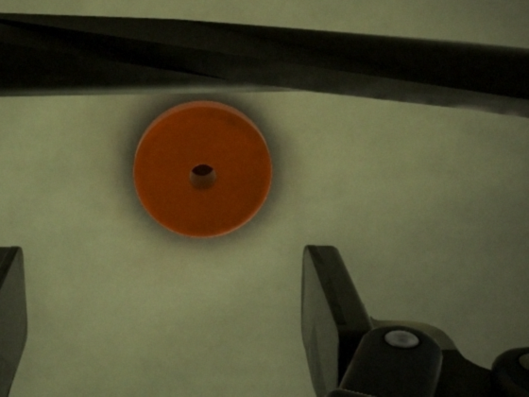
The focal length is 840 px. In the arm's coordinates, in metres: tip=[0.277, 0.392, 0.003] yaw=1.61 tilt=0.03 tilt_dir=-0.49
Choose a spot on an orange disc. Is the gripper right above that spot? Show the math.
Orange disc: pixel (209, 198)
Spot straight below the gripper: (167, 190)
Error right in the picture ≈ 0.011 m
Error up in the picture ≈ -0.001 m
Picture right, in the arm's axes = (cos(yaw), sin(yaw)) = (cos(1.61), sin(1.61)) = (-0.039, 0.999)
Picture up, in the arm's axes = (-sin(yaw), cos(yaw)) = (-0.999, -0.039)
Move = error right × picture right + error up × picture up = 0.011 × (-0.039, 0.999) + (-0.001) × (-0.999, -0.039) = (0.001, 0.011) m
Goal = tip + move = (0.277, 0.392) + (0.001, 0.011) = (0.278, 0.403) m
Length of the move = √(0.001² + 0.011²) = 0.011 m
Lined up (within 0.02 m)? 0.011 < 0.02, so yes
